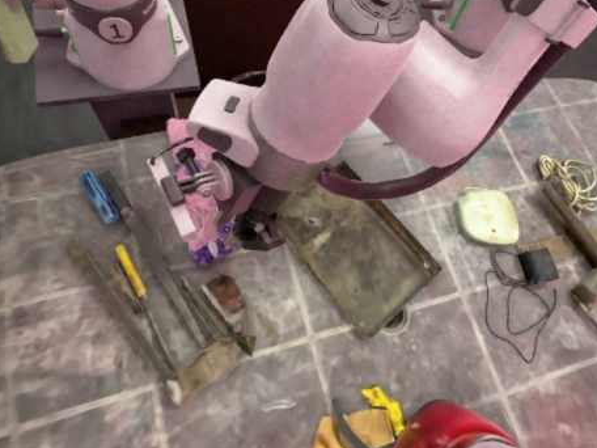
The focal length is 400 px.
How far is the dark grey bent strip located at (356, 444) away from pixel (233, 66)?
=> 826 mm
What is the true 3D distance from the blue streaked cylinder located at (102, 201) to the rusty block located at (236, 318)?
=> 242 mm
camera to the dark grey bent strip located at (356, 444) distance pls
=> 509 mm
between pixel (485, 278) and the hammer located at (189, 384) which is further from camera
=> Pixel (485, 278)
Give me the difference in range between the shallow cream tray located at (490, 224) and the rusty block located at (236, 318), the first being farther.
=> 118 mm
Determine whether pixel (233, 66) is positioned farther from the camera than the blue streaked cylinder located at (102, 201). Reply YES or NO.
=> YES
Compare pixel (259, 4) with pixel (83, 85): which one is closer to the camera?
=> Pixel (83, 85)
